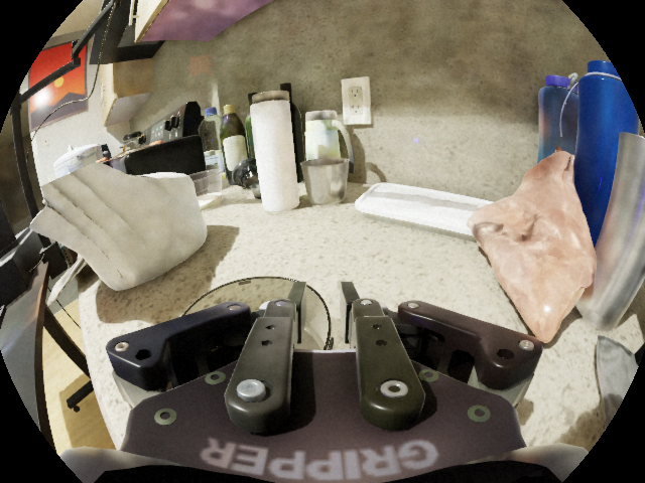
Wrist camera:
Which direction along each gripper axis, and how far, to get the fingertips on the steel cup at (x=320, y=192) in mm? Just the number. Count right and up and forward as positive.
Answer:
-3, 93, 294
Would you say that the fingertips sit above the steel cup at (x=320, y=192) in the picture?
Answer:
No
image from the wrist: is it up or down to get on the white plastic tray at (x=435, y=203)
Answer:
up
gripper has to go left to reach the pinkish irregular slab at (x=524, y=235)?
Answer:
No
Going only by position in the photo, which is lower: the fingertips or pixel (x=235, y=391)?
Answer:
Pixel (x=235, y=391)
